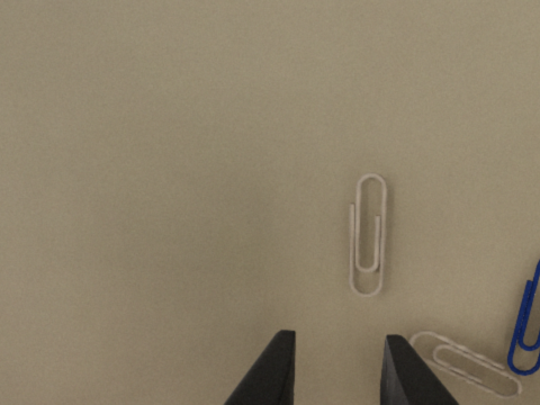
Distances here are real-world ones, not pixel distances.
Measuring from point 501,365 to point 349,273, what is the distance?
39mm

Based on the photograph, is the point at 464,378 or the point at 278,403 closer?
the point at 278,403

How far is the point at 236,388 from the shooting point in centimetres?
9.0

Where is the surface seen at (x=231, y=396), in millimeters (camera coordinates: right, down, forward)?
(-5, 26, 87)

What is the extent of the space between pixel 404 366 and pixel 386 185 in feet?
0.139

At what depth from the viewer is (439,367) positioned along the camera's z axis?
0.459 ft

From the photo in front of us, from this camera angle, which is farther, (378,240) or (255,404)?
(378,240)

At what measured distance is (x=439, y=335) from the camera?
0.452ft

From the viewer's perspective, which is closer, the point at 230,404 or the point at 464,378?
the point at 230,404

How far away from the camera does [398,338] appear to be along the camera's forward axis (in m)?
0.111

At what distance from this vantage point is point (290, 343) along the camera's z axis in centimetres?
10.7

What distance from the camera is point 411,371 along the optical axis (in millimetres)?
96

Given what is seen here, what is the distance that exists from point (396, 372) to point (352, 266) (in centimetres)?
4.1

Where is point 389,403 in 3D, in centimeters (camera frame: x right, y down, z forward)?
(1.9, 3.2, 10.3)

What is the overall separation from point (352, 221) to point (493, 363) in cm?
4.4

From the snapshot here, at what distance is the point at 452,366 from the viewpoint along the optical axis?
140 millimetres

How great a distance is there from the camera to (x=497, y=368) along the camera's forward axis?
0.139 m
